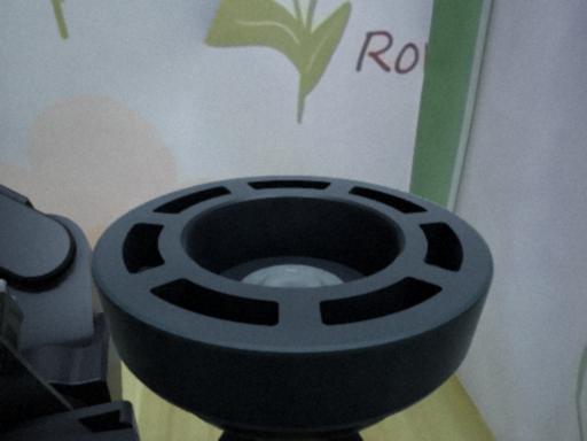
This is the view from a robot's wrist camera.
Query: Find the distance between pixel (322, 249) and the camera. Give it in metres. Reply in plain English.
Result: The distance from the camera to pixel (322, 249) is 0.092 m.
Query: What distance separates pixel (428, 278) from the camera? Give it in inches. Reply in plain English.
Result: The distance between the lens and pixel (428, 278) is 2.4 in.
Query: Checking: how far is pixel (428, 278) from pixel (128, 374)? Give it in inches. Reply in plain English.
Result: The actual distance between pixel (428, 278) and pixel (128, 374) is close to 25.1 in.
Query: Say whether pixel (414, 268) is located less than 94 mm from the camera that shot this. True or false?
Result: true
